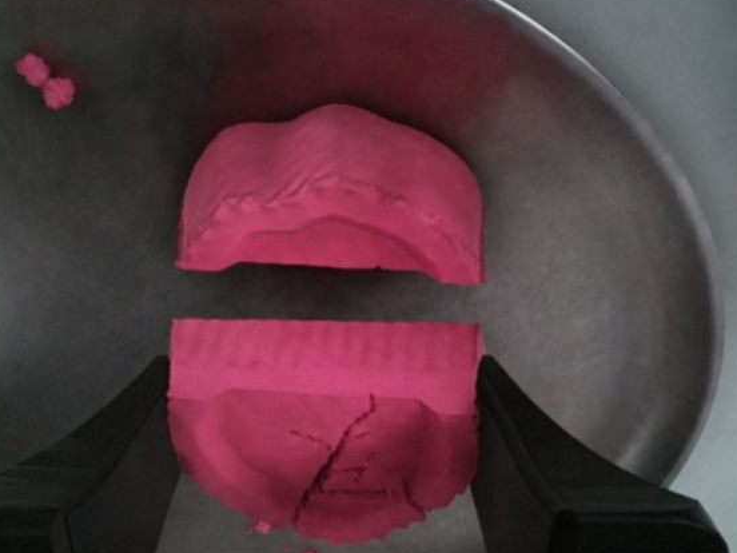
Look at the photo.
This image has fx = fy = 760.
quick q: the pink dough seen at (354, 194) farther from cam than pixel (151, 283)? nope
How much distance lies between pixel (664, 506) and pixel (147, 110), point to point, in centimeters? Best guess: 12.2 cm.
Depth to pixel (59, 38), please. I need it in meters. It's 0.149 m away.
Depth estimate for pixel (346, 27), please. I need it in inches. Roughly 5.8 in from the viewpoint.
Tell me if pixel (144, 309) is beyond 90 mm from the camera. yep
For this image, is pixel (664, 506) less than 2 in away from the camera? nope
